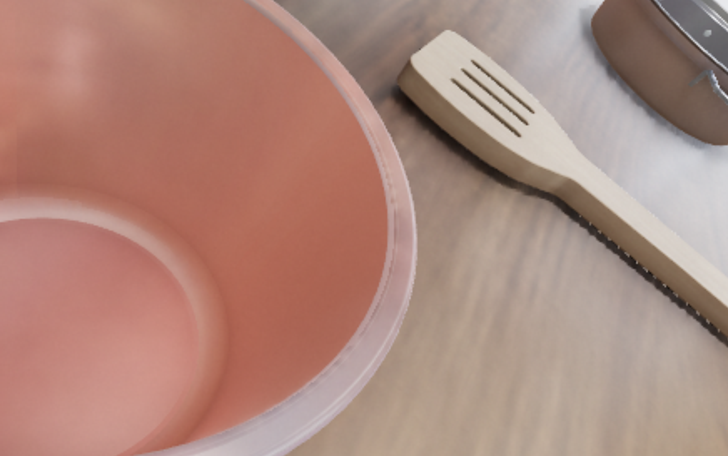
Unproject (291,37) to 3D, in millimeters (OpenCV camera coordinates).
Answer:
(-8, -21, 63)

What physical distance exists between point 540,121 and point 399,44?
47 mm

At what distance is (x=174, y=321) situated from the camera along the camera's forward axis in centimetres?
7.8

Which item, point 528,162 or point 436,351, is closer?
point 436,351

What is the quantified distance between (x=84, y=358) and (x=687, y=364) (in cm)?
14.2

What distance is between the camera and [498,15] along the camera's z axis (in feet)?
0.728

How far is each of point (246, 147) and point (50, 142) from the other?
0.087ft

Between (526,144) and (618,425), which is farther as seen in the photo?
(526,144)

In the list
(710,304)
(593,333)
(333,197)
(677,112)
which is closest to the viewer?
(333,197)

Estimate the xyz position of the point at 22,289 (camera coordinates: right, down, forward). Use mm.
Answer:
(-45, 8, 71)

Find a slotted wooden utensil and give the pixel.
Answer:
(485, 121)

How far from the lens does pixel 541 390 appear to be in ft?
0.368

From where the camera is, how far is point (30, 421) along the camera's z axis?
62 mm

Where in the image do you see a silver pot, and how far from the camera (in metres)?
(660,54), 0.229 metres

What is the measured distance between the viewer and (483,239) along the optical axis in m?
0.133

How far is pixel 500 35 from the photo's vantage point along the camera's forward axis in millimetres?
211

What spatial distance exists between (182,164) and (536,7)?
0.217 m

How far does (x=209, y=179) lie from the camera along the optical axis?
0.250ft

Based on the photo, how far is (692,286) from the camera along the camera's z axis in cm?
15.4
